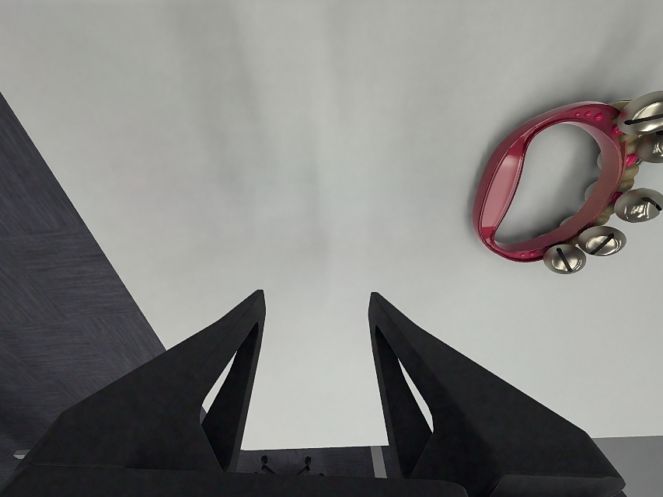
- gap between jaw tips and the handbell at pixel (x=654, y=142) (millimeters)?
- Around 193 millimeters, I'd say.
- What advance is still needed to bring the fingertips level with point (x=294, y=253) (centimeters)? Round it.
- 9 centimeters more.
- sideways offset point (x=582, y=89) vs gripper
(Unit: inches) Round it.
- Just about 6 inches right.
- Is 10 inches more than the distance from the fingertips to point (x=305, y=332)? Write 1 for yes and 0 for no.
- 1
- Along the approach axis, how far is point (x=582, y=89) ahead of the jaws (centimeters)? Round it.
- Around 9 centimeters to go.
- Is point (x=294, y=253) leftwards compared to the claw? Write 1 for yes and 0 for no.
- 1
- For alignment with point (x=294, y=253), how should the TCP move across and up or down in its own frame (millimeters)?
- Shift 19 millimeters left and 27 millimeters down.
